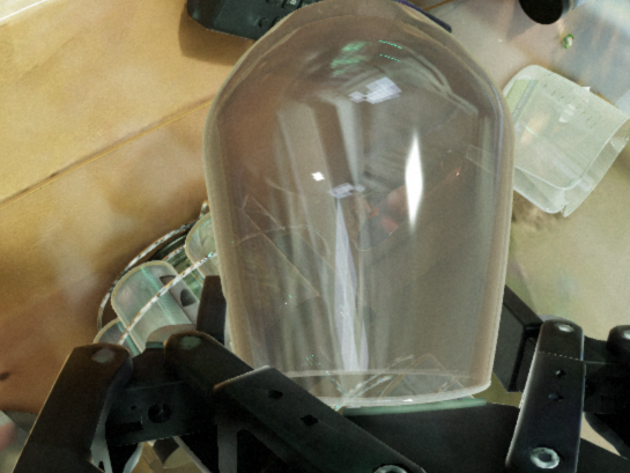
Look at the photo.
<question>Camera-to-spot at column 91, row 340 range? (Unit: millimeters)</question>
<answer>About 330 mm.</answer>
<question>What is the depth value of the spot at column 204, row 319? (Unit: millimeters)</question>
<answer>About 128 mm.</answer>
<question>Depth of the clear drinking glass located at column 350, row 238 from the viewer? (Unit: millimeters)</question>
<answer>About 112 mm.</answer>
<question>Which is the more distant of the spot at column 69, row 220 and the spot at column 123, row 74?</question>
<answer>The spot at column 69, row 220.</answer>
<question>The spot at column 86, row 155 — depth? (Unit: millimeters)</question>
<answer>About 230 mm.</answer>
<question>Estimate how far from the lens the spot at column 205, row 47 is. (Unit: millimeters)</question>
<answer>About 236 mm.</answer>
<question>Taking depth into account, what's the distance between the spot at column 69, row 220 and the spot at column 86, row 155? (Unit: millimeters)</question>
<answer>About 39 mm.</answer>
